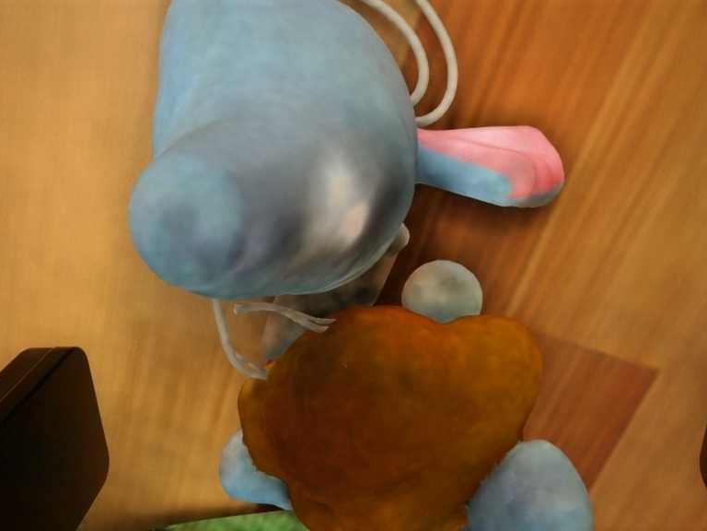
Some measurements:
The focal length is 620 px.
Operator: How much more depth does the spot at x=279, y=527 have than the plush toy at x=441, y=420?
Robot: about 4.5cm
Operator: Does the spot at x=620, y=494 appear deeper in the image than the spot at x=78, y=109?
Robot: yep
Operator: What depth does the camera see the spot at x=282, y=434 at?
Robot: about 7.8cm
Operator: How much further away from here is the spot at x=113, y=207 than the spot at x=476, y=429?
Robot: about 2.8cm
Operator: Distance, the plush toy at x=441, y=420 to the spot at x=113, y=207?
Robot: about 6.3cm
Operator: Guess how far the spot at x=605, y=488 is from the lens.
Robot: about 11.8cm
